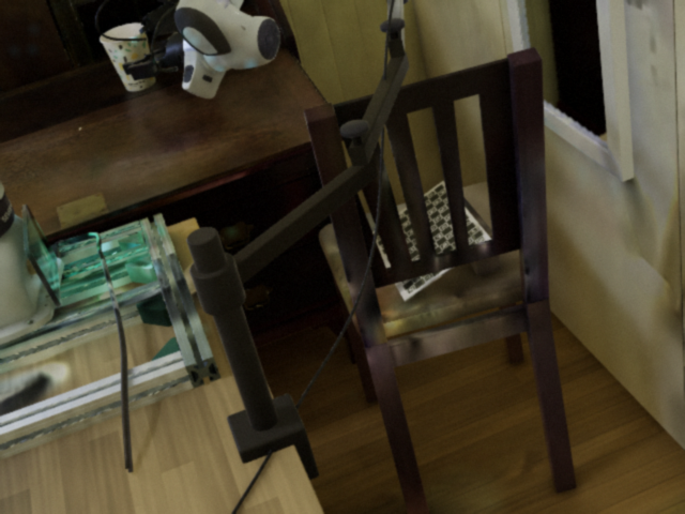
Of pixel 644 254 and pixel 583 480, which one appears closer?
pixel 644 254

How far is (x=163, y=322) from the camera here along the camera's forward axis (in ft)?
4.55

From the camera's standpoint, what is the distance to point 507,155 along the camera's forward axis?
151.9 centimetres

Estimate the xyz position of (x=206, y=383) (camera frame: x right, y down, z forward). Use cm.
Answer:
(-17.3, 16.1, 127.3)

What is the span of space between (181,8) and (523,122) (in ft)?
1.98

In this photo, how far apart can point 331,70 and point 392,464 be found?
1.06 metres

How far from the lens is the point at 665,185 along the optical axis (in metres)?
1.68

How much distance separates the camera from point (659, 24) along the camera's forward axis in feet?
4.97

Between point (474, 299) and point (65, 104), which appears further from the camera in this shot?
point (65, 104)

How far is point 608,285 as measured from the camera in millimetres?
2043

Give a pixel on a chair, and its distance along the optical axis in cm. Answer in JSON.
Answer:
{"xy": [519, 124], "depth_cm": 145.0}

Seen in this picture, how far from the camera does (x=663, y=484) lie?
1936 mm

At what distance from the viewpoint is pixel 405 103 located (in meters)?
1.41

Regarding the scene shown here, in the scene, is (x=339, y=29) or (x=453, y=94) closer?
(x=453, y=94)

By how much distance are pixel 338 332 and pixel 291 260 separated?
0.24 m

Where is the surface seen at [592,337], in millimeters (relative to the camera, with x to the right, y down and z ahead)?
(556, 180, 2228)

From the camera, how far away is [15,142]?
187.9 centimetres

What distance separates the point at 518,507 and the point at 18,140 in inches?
46.90
